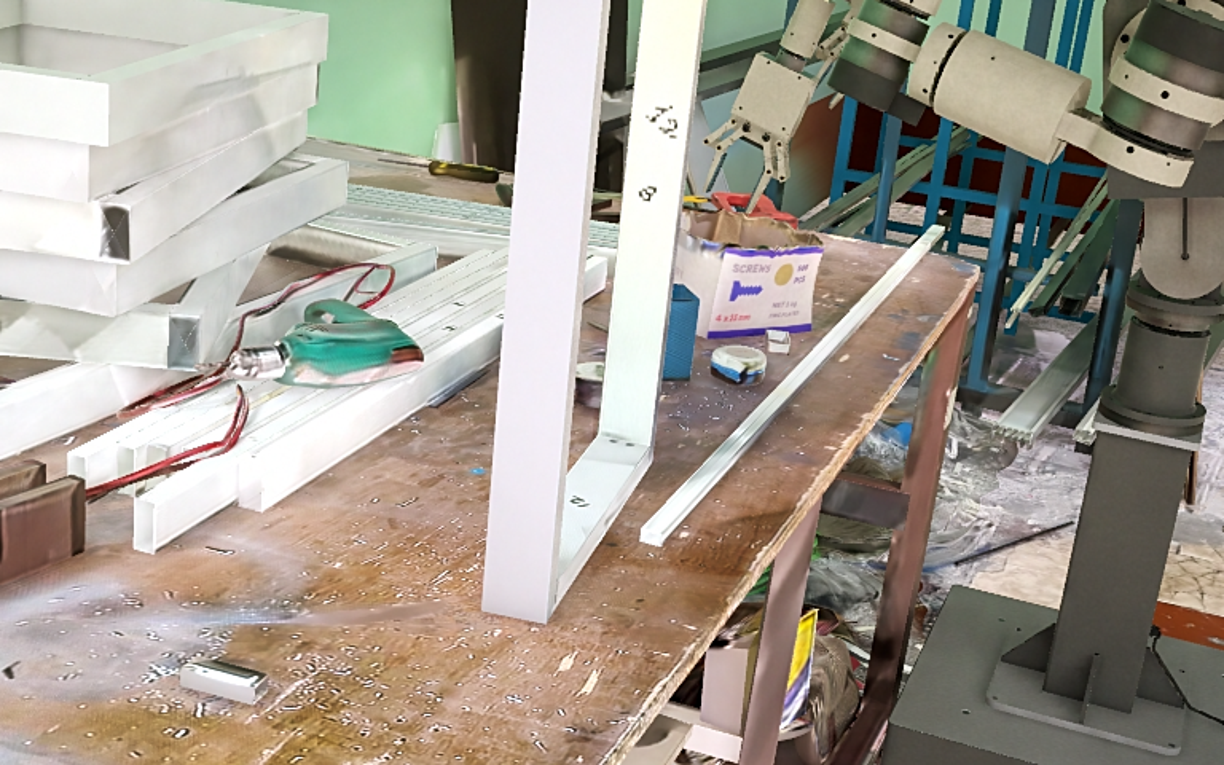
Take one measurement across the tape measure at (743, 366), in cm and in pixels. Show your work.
Actual size ≈ 5.8 cm
Endpoints: (710, 364), (764, 368)
Apparent size = √((764 − 710)² + (368 − 364)²) = 54 px
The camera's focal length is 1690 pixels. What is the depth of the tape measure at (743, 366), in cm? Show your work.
Depth = focal length × actual size / apparent size = 1690 × 5.8 / 54 = 181.5 cm
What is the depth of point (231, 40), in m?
1.654
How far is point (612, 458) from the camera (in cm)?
149.2
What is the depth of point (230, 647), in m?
1.151
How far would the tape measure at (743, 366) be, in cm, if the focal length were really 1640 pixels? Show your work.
Depth = focal length × actual size / apparent size = 1640 × 5.8 / 54 = 176.1 cm
